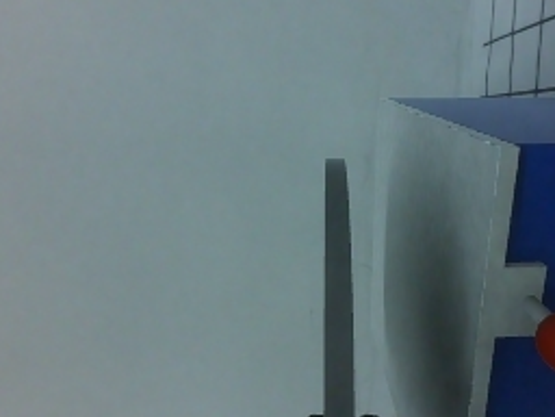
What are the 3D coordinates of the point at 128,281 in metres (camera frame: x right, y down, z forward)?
(-0.155, 0.077, 0.488)

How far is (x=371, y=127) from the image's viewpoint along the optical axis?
1.436 ft

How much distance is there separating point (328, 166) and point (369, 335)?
39.1cm

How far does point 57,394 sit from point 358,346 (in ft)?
1.122

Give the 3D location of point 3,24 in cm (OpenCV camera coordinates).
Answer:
(-25.4, -17.4, 43.7)

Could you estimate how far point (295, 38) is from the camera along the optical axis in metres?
0.423

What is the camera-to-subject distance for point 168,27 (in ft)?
1.405

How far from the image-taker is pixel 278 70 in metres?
0.431

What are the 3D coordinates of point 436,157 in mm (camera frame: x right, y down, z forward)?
(63, -20, 163)

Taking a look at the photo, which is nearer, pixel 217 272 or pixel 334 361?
pixel 334 361

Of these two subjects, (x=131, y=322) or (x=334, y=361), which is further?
(x=131, y=322)

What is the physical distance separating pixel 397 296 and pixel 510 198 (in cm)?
13.5

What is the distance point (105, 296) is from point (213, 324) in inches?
4.69

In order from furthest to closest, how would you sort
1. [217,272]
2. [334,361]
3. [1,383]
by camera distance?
[1,383], [217,272], [334,361]

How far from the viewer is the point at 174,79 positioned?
1.439 feet

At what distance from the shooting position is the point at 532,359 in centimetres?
13.5

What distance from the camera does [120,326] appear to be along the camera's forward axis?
50.0 cm

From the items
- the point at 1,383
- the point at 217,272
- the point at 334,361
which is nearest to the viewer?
the point at 334,361

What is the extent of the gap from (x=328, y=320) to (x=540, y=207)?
0.072 m

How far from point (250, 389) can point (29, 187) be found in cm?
32.1

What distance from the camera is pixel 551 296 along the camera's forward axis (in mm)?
127

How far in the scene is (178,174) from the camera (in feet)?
1.508
